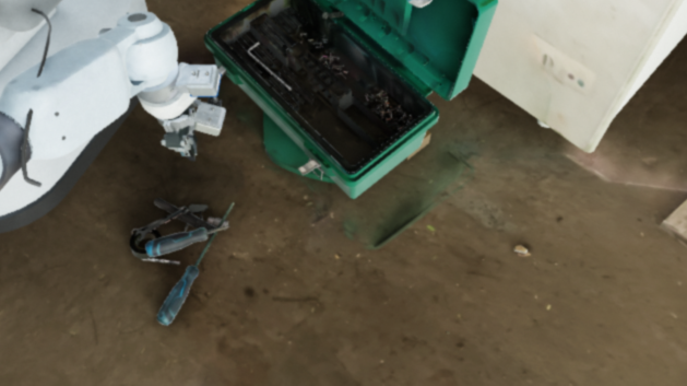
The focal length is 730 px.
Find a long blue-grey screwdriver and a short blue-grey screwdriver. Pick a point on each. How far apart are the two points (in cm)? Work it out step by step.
Long blue-grey screwdriver: pixel (186, 283), depth ≈ 130.4 cm
Short blue-grey screwdriver: pixel (164, 242), depth ≈ 132.4 cm
Gap across the image ≈ 8.4 cm
Depth gap = 132.4 - 130.4 = 2.0 cm
Total distance = sqrt(gap across the image^2 + depth gap^2) = sqrt(8.4^2 + 2.0^2) = 8.6 cm
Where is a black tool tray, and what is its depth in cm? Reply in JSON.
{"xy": [368, 107], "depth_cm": 143.2}
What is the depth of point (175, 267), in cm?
135.1
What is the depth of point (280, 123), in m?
1.479
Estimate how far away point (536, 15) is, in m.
1.259
